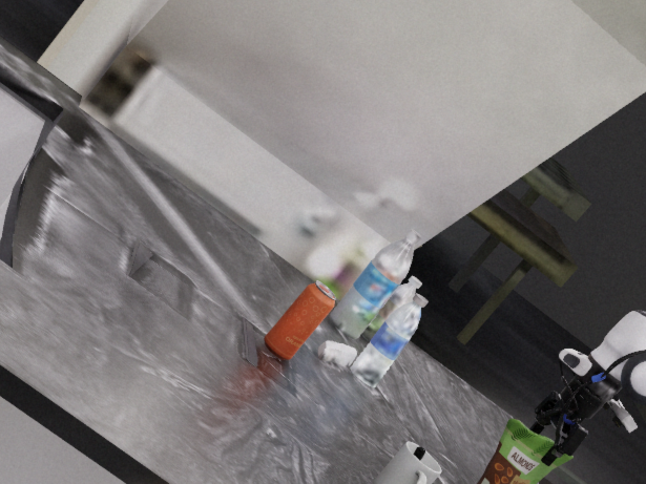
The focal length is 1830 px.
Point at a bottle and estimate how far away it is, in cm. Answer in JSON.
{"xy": [380, 280], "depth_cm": 393.4}
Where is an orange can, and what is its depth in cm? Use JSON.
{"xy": [285, 334], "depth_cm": 348.4}
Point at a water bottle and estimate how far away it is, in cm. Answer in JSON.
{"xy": [387, 339], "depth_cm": 374.6}
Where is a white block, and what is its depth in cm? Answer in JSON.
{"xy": [328, 349], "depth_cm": 369.1}
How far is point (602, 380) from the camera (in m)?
3.480
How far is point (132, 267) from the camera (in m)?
3.355
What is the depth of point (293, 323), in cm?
347.9
